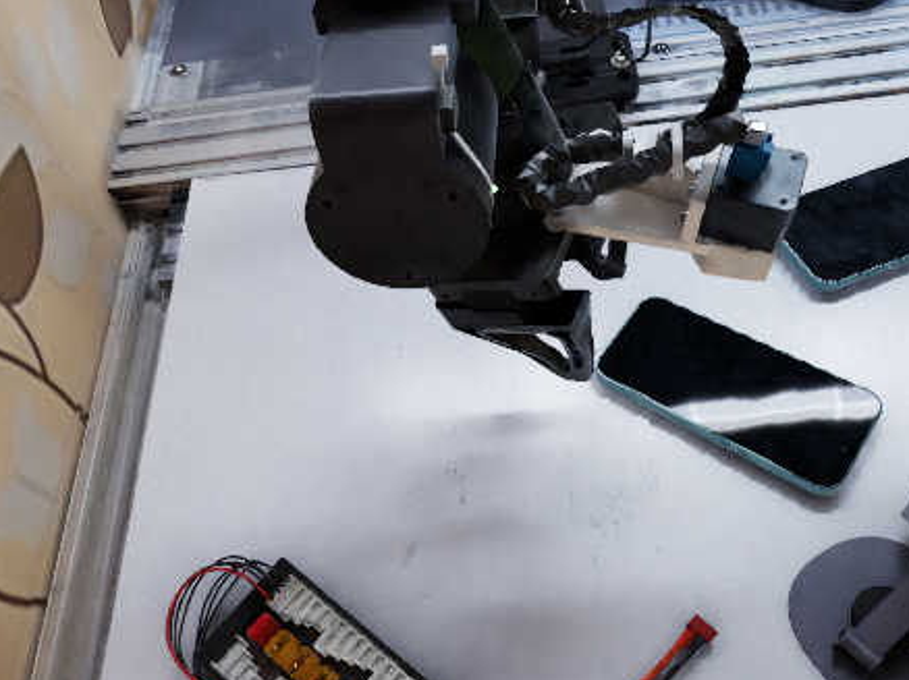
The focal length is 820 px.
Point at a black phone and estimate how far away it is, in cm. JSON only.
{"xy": [700, 353], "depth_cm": 48.2}
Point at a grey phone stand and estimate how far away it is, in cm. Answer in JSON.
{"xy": [872, 656], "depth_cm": 37.7}
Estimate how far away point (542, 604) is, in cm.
42.6
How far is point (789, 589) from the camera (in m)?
0.413
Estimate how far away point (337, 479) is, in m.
0.481
